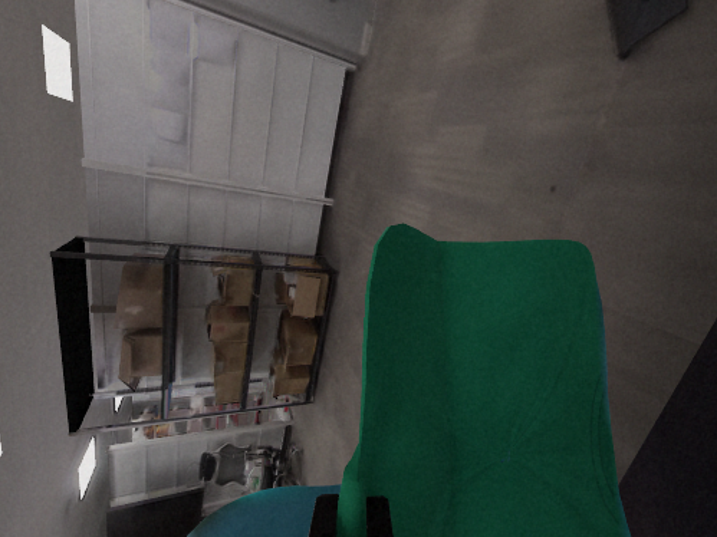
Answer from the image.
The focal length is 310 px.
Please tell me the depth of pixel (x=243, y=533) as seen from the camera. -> 186 mm
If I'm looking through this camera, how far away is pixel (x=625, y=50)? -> 887 mm
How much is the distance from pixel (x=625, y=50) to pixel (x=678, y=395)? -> 1055 mm
